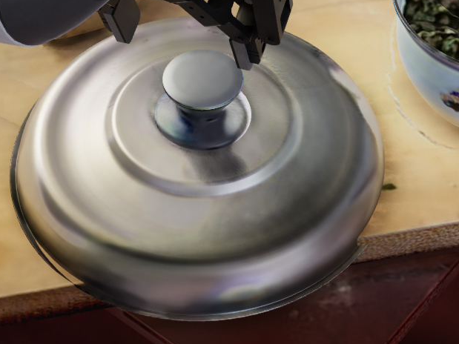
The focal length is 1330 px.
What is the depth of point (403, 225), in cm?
82.0
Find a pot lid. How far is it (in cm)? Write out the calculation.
Location: (128, 172)
Edge pixels: (15, 140), (378, 200)
Span in pixels = sqrt((378 - 15)^2 + (200 - 140)^2) = 368 px
Physical span: about 22.9 cm
Distance = focal length * physical span / span in pixels = 1330 * 22.9 / 368 = 82.8 cm
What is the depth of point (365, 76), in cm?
91.3
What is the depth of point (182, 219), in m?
0.786
